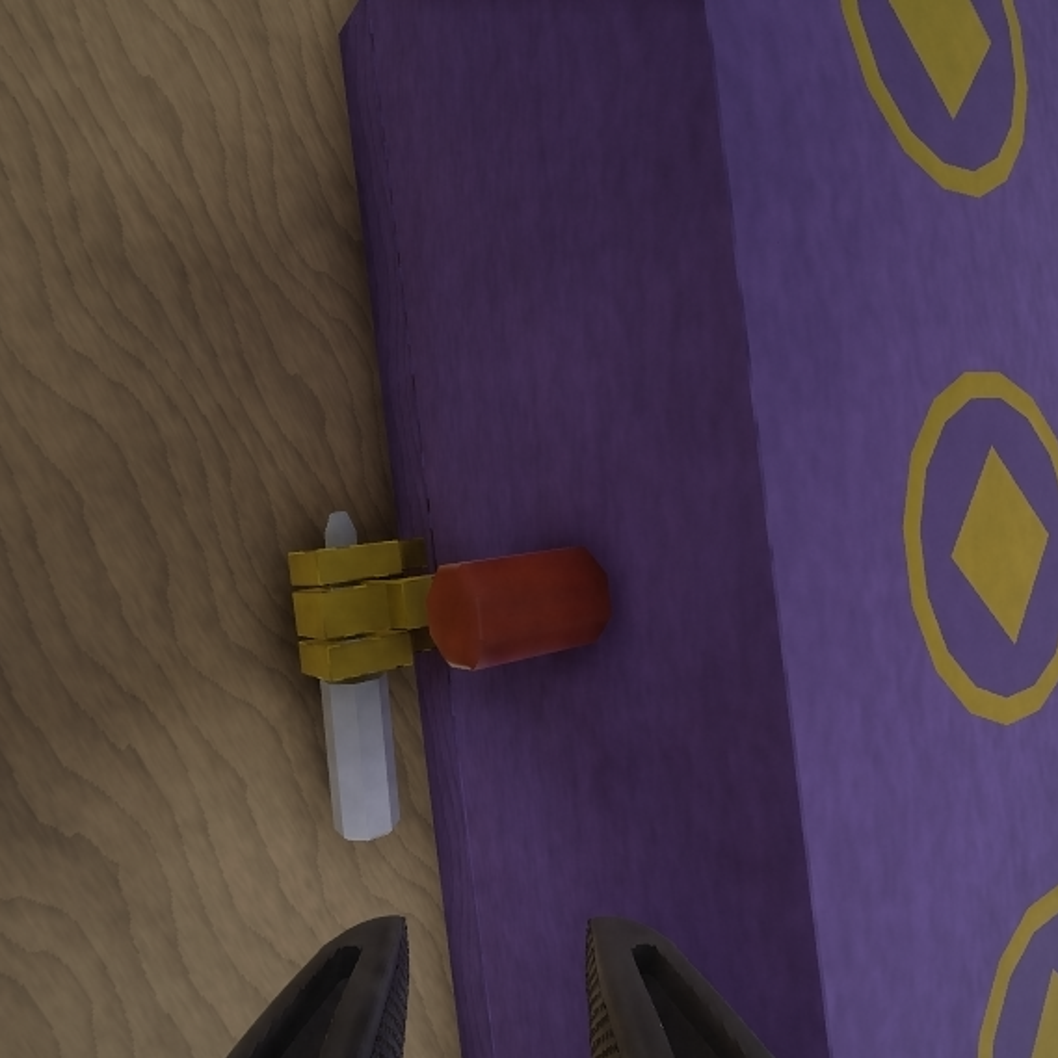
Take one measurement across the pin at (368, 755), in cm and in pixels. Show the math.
Physical size ≈ 1.3 cm
Edge pixels: (327, 760), (393, 753)
Size in the image = sqrt((393 - 327)^2 + (760 - 753)^2) = 66 px
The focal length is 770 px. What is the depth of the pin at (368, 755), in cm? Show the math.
Depth = focal length * physical size / size in the image = 770 * 1.3 / 66 = 15.2 cm
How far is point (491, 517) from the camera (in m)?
0.141
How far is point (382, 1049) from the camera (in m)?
0.068
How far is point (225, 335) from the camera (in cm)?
15.7
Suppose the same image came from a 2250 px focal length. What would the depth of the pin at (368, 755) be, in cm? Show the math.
Depth = focal length * physical size / size in the image = 2250 * 1.3 / 66 = 44.3 cm
